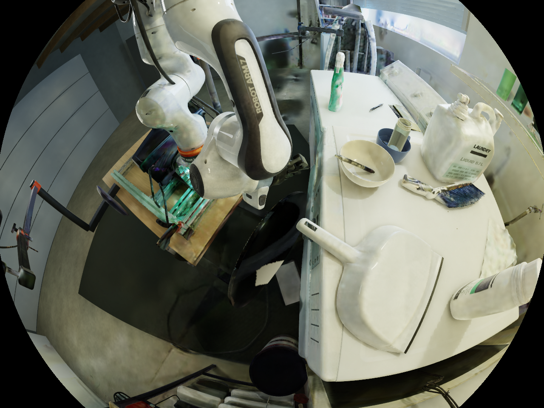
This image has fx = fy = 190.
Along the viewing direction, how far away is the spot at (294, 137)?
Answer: ~208.6 centimetres.
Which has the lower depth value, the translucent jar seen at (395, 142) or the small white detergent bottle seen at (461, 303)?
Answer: The small white detergent bottle.
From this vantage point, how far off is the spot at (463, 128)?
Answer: ~26.9 centimetres.
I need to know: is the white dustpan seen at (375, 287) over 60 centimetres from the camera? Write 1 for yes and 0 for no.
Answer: 0
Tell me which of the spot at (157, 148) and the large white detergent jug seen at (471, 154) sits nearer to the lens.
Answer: The large white detergent jug seen at (471, 154).
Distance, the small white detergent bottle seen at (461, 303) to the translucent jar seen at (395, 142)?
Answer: ~44.6 centimetres.
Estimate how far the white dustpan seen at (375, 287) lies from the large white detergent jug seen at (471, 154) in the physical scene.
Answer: ~44.6 centimetres.
